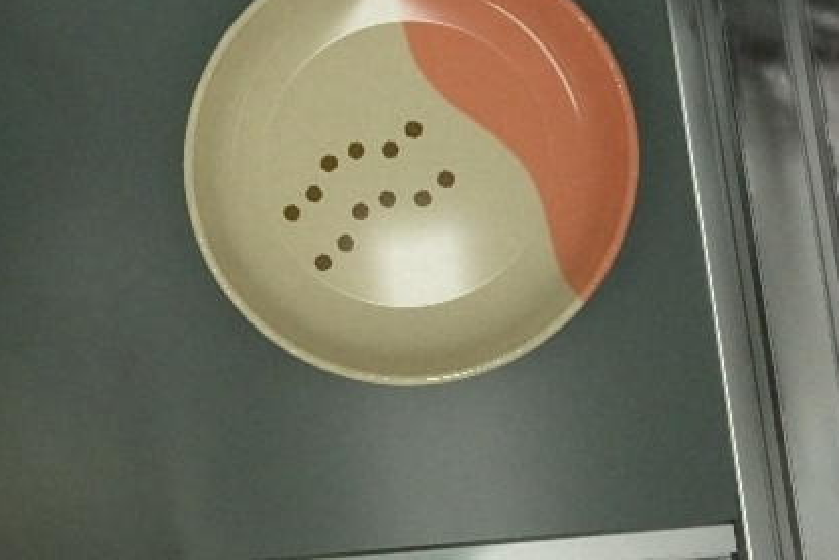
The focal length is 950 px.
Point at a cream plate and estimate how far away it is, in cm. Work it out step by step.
Location: (435, 207)
Edge pixels: (183, 160), (638, 160)
Size in pixels = 638 - 183 = 455 px
Physical size ~ 16.0 cm
Depth = focal length * physical size / size in pixels = 950 * 16.0 / 455 = 33.4 cm
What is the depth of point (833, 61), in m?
0.35
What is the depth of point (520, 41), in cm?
34.9
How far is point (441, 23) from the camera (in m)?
0.35
